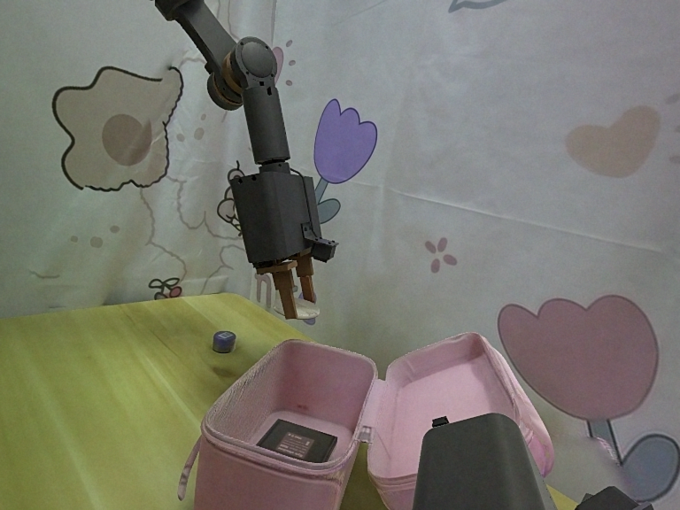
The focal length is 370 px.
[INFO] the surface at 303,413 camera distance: 44.3cm
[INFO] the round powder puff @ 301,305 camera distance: 45.4cm
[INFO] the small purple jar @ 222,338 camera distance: 56.1cm
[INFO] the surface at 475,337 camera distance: 39.2cm
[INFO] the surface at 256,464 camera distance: 25.9cm
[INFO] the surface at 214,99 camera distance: 47.3cm
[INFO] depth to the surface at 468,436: 15.7cm
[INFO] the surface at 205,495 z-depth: 27.2cm
